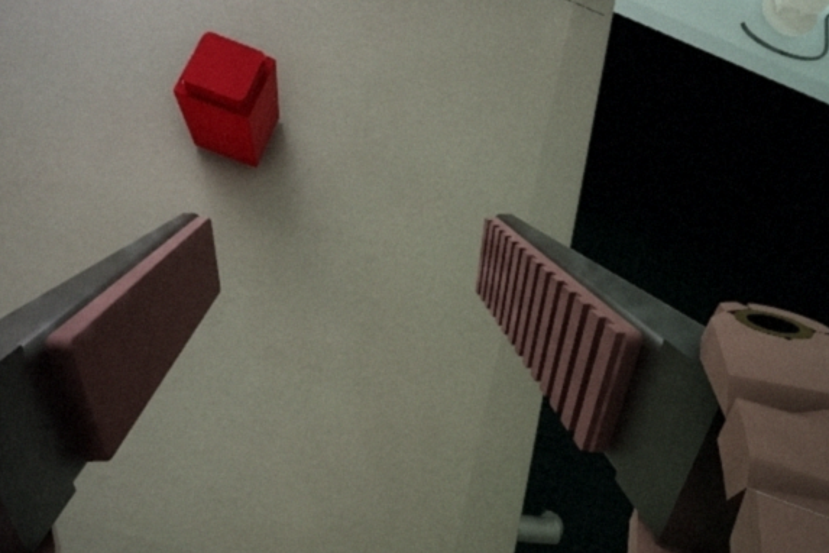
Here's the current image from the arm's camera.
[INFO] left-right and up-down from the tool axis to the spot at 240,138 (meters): left 0.047, up 0.019
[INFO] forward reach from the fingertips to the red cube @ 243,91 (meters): 0.083
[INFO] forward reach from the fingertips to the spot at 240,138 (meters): 0.094
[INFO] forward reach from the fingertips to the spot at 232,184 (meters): 0.106
